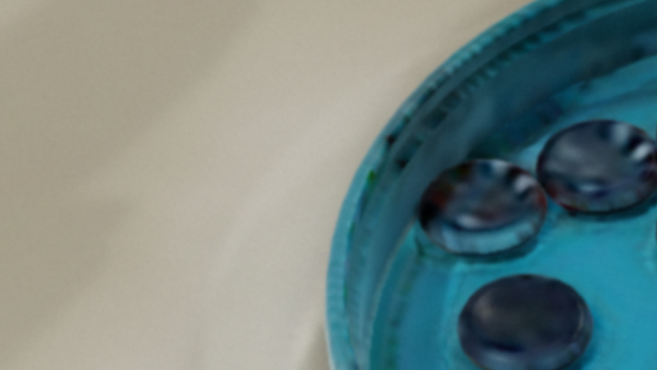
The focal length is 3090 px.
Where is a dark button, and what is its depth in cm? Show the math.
Pixel: (481, 202)
Edge pixels: (417, 208), (547, 208)
Apparent size = 547 - 417 = 130 px
Physical size ≈ 1.3 cm
Depth = focal length * physical size / apparent size = 3090 * 1.3 / 130 = 30.9 cm
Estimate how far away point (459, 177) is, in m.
0.317
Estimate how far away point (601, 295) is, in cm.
30.6
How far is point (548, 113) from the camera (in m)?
0.327
